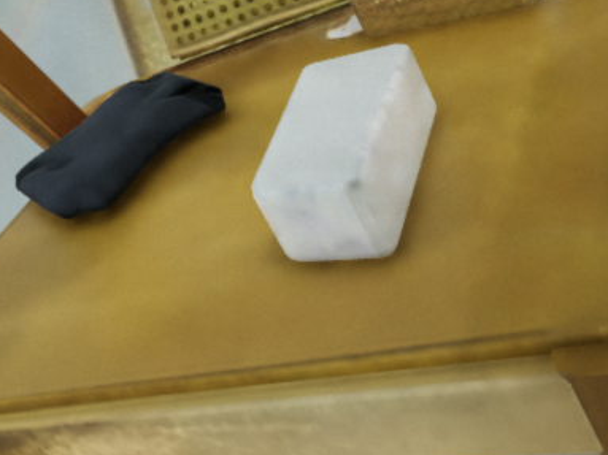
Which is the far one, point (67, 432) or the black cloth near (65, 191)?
the black cloth near (65, 191)
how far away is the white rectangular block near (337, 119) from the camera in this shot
0.431 meters
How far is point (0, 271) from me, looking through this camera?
0.592 meters
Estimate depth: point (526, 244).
0.367 meters
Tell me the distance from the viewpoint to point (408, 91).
0.457 meters
